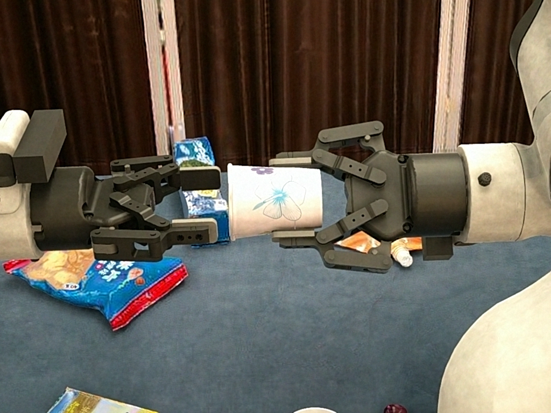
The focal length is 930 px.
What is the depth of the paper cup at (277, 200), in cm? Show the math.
Real size ≈ 8.1 cm
Opposite edges: (228, 202), (322, 200)
Apparent size = √((322 - 228)² + (202 - 200)²) = 94 px
Distance = focal length · real size / apparent size = 930 · 8.1 / 94 = 80.1 cm
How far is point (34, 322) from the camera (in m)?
1.04
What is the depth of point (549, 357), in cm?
35.9
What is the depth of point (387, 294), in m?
1.07
